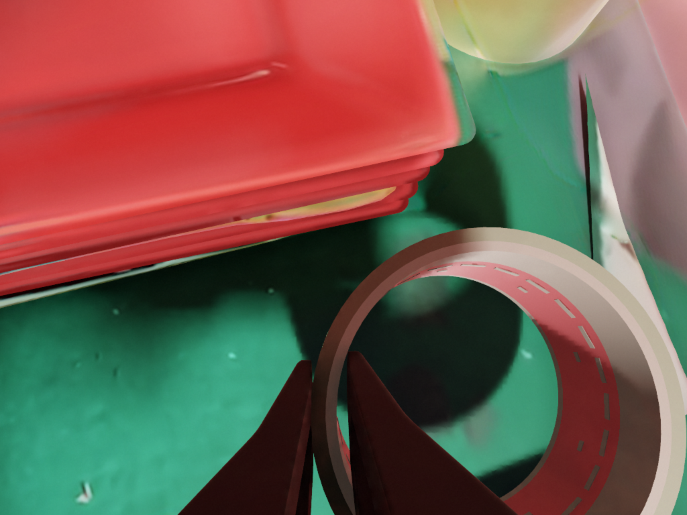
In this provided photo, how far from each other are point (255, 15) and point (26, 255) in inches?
4.16

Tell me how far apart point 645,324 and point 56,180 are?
0.513 ft

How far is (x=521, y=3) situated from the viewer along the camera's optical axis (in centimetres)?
17.4

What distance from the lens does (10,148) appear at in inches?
4.99

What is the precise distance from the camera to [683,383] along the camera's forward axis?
0.575ft

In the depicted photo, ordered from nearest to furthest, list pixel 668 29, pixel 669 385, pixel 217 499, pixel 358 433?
pixel 217 499 → pixel 358 433 → pixel 669 385 → pixel 668 29

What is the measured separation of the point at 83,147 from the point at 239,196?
0.148 feet

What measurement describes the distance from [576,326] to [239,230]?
0.360ft

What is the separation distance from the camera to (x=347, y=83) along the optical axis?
136 mm

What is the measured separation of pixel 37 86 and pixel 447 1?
0.159m

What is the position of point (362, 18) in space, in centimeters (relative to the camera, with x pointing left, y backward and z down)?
(-0.6, -13.7, -7.3)

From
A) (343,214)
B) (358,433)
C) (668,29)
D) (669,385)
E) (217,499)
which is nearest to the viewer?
(217,499)

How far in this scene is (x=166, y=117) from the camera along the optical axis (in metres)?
0.131

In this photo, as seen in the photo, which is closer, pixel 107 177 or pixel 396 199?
pixel 107 177

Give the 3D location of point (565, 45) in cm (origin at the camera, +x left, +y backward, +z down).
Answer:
(-10.3, -20.7, -9.8)

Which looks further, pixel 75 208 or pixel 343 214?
pixel 343 214

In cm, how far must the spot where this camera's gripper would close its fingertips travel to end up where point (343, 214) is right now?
7.0

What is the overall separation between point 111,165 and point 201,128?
0.027 metres

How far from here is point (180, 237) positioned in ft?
0.496

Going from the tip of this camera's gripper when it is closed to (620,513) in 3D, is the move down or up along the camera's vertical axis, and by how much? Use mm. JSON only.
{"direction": "down", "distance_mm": 31}

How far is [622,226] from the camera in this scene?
0.643 feet

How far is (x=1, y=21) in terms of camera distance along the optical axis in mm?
142

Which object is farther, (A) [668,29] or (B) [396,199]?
(A) [668,29]

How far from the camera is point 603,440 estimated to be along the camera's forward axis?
0.122 meters

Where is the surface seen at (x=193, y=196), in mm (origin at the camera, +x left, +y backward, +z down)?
(40, -120, -17)

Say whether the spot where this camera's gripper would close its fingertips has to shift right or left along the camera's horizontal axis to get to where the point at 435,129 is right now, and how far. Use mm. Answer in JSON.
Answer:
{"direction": "right", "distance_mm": 30}

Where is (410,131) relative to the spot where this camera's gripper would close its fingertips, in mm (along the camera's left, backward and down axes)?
(-23, -17, -66)
